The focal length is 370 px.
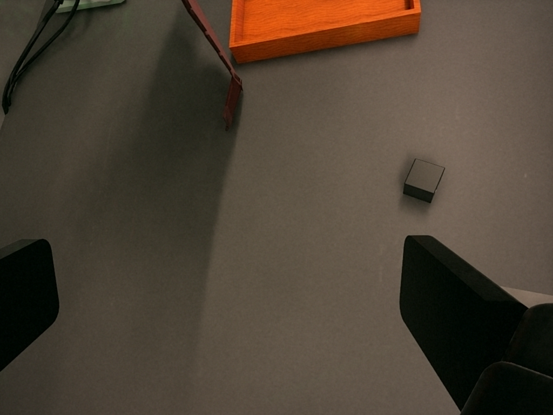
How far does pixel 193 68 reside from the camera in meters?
0.655

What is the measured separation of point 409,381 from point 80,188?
579 millimetres

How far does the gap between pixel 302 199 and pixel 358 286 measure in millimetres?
140

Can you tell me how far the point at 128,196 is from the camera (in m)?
0.607

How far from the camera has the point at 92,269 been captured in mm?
582

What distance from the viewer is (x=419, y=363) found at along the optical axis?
1.397 ft

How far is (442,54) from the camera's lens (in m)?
0.537

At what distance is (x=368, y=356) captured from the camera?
44.2 centimetres

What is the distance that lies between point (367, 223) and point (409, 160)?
103 millimetres

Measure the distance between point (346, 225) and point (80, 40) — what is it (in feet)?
2.180

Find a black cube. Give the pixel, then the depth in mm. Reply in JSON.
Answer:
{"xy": [425, 181], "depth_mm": 450}

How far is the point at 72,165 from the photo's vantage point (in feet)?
2.168

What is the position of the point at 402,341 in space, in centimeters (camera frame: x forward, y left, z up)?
(43.7, -14.7, -15.7)

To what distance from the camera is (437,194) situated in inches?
18.83

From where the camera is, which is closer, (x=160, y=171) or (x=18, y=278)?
(x=18, y=278)

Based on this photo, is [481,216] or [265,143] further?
[265,143]

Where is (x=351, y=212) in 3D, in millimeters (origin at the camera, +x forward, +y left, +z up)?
(501, -101, -6)

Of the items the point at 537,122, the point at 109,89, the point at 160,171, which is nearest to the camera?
the point at 537,122
